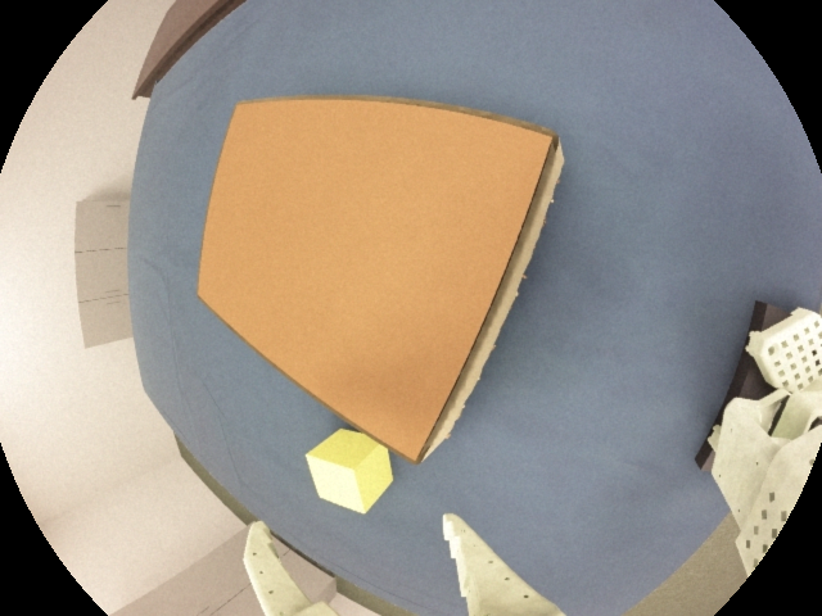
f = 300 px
(1) from the fingertips, is the yellow block under 5 centimeters away
Solution: No.
(2) from the fingertips, is the brown cardboard box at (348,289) under 8 centimeters away
Solution: No.
(3) from the fingertips, is the surface at (207,130) under 20 centimeters away
Solution: No.
